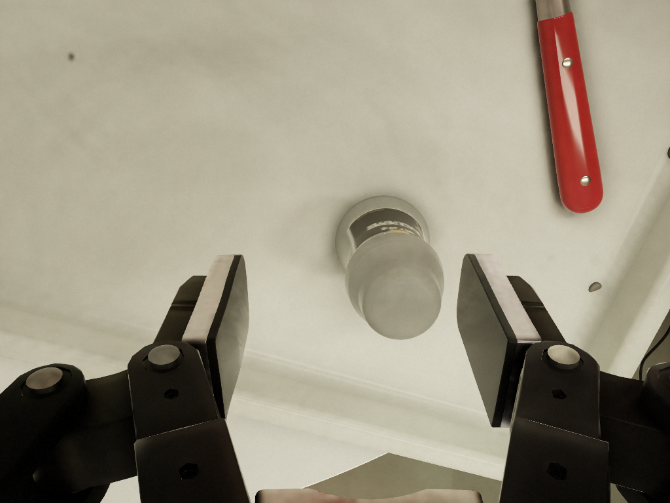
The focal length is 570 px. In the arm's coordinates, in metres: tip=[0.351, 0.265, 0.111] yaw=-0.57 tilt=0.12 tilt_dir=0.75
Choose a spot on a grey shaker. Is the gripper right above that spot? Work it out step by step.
Grey shaker: pixel (387, 228)
Spot straight below the gripper: (337, 175)
Error right in the picture ≈ 0.018 m
Error up in the picture ≈ -0.013 m
Picture right, in the arm's axes = (cos(yaw), sin(yaw)) = (cos(-0.57), sin(-0.57)) = (0.842, -0.540)
Picture up, in the arm's axes = (-sin(yaw), cos(yaw)) = (0.540, 0.842)
Move = error right × picture right + error up × picture up = 0.018 × (0.842, -0.540) + (-0.013) × (0.540, 0.842) = (0.008, -0.021) m
Goal = tip + move = (0.351, 0.265) + (0.008, -0.021) = (0.359, 0.244) m
Length of the move = √(0.008² + (-0.021)²) = 0.022 m
Lined up (within 0.02 m)? 0.022 ≥ 0.02, so no
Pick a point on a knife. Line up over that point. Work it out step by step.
Knife: pixel (572, 145)
Spot straight below the gripper: (337, 175)
Error right in the picture ≈ 0.099 m
Error up in the picture ≈ 0.015 m
Picture right, in the arm's axes = (cos(yaw), sin(yaw)) = (cos(-0.57), sin(-0.57)) = (0.842, -0.540)
Picture up, in the arm's axes = (-sin(yaw), cos(yaw)) = (0.540, 0.842)
Move = error right × picture right + error up × picture up = 0.099 × (0.842, -0.540) + 0.015 × (0.540, 0.842) = (0.091, -0.041) m
Goal = tip + move = (0.351, 0.265) + (0.091, -0.041) = (0.442, 0.224) m
Length of the move = √(0.091² + (-0.041)²) = 0.100 m
Lined up already (within 0.02 m)? 0.100 ≥ 0.02, so no
